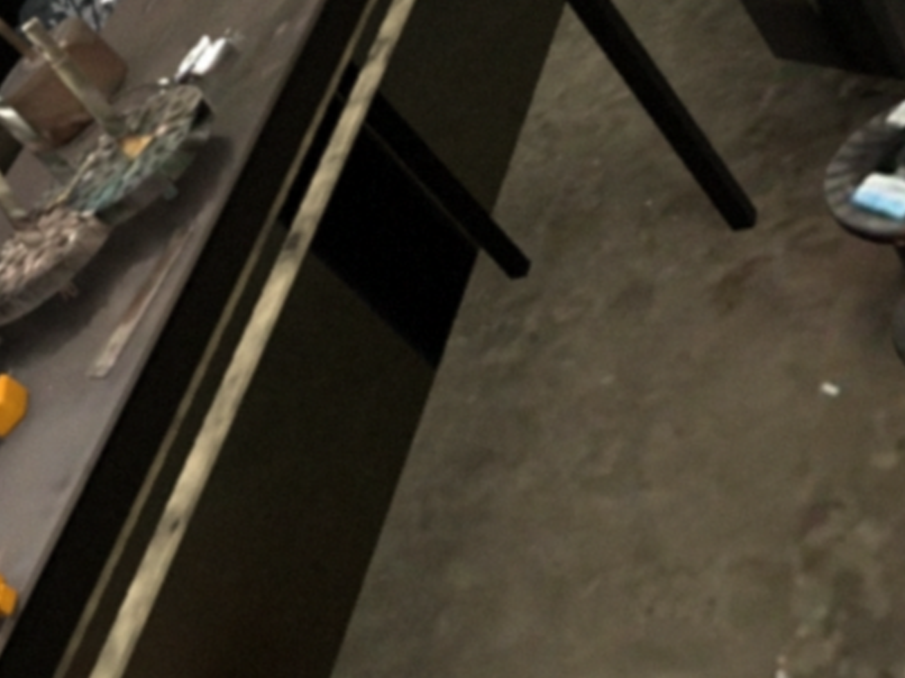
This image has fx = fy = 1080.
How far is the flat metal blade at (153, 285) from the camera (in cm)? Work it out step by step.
Real size ≈ 11.6 cm
Opposite edges: (94, 379), (191, 227)
Apparent size = √((191 − 94)² + (379 − 227)²) = 180 px
Depth = focal length × real size / apparent size = 1080 × 11.6 / 180 = 69.6 cm
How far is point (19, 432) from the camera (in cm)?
68.3
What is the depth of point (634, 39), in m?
1.225
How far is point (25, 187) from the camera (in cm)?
102.8
